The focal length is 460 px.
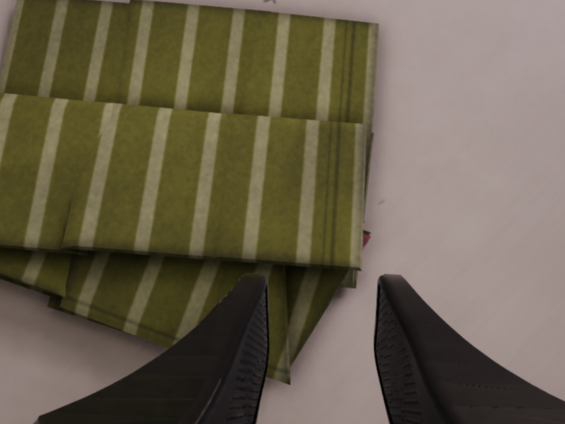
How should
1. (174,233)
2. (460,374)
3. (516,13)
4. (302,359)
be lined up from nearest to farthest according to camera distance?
1. (460,374)
2. (174,233)
3. (302,359)
4. (516,13)

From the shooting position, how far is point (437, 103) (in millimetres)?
268

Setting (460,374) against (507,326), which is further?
(507,326)

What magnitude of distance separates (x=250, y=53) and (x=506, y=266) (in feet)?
0.610

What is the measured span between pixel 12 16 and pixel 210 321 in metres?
0.273

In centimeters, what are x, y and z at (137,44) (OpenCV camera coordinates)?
(-8.1, -9.3, 26.3)

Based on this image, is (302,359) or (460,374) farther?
(302,359)

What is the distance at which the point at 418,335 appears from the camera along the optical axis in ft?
0.287

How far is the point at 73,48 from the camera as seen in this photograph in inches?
10.48

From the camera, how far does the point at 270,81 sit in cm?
25.6

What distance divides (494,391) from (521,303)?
0.690 feet

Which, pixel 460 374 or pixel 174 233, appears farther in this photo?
pixel 174 233

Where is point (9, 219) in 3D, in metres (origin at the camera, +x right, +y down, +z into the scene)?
(-0.132, 0.004, 0.230)

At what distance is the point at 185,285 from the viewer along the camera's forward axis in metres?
0.232

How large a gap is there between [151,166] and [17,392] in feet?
0.461

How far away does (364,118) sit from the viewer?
253mm

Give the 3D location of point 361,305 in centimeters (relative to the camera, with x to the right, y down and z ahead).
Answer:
(4.4, 5.2, 25.3)

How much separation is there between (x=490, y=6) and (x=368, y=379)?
0.759 feet

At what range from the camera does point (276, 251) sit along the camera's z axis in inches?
8.78

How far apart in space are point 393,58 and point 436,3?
0.045 m

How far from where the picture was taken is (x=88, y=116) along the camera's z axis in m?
0.240

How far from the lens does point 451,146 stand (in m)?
0.265

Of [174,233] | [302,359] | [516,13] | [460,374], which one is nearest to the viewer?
[460,374]
